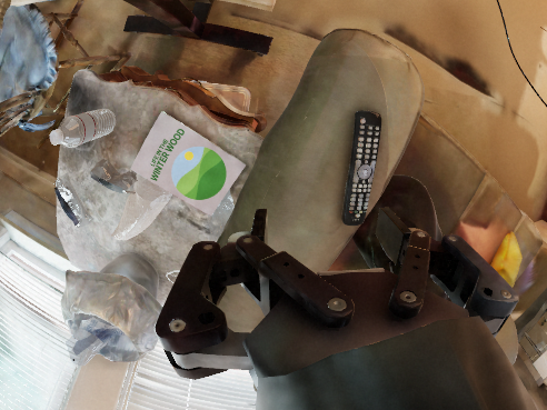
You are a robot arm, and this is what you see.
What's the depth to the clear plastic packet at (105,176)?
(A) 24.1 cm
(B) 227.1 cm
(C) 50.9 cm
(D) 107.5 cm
(C)
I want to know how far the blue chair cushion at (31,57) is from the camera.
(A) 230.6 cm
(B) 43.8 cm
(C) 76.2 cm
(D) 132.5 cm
(B)
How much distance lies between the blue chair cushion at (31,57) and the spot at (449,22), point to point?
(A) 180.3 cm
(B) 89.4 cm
(A)
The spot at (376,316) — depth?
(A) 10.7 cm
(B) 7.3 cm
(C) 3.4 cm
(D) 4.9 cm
(B)
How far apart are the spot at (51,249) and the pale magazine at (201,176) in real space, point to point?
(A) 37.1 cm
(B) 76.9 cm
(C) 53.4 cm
(B)
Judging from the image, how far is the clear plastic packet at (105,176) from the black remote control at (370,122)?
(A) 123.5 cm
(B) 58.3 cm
(B)
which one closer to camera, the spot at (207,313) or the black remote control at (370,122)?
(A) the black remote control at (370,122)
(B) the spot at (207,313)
(B)
